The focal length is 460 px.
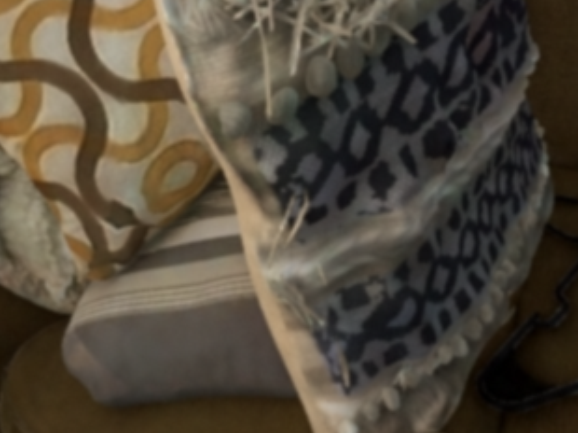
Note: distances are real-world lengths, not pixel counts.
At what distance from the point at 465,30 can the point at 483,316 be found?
214mm

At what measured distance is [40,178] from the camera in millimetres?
437

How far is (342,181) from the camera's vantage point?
26.7cm

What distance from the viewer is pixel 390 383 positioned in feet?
1.14

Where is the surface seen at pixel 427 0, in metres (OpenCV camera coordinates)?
(0.069, -0.111, 0.239)

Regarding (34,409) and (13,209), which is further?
(13,209)

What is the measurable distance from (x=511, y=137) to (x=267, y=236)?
0.817 feet

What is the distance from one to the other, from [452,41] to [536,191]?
257 millimetres

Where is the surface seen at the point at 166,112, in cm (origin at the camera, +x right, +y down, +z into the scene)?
(-12.2, -10.3, 43.4)

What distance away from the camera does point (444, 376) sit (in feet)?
1.18

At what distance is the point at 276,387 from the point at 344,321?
13.5cm

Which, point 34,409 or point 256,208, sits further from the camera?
point 34,409

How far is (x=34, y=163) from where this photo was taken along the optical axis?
0.43 meters

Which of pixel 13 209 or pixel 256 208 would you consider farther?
pixel 13 209

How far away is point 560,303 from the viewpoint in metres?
0.48

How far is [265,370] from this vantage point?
1.369 ft

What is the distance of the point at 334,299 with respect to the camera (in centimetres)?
31.4
